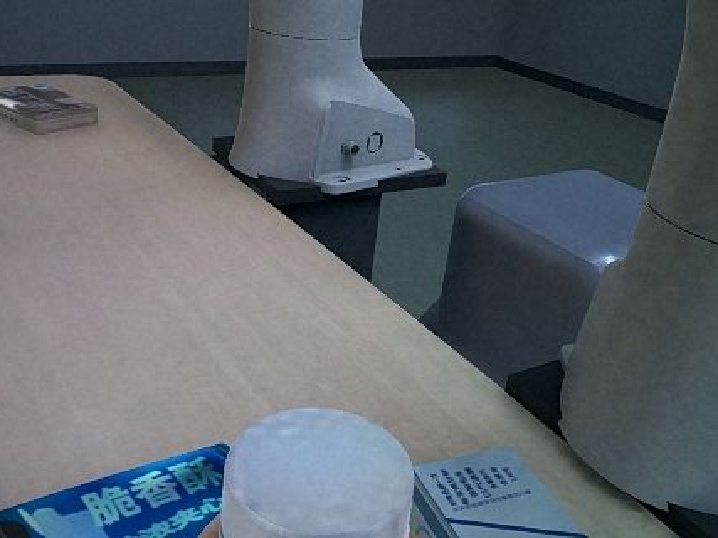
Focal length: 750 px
Does the brown package at x=59, y=110 sit beyond the 380 millimeters mark from the camera? Reply YES or NO.
YES

Please estimate how far pixel x=675, y=400 lies from the brown package at x=59, y=110.
721 millimeters

Pixel x=602, y=508 is less than 160 millimeters from camera, true? Reply YES or NO.
NO

Pixel x=681, y=352 — depth?
368 millimeters

Distance of pixel x=98, y=343 from the lens?
482 millimeters

Could you check if pixel x=9, y=528 is closer to the camera than 200 millimeters? Reply YES or NO.
NO

Am I right that pixel x=666, y=293 is closer to the camera than pixel x=259, y=98, or not? Reply YES or NO.
YES

How far back from the lens is pixel x=675, y=400?
375 millimeters

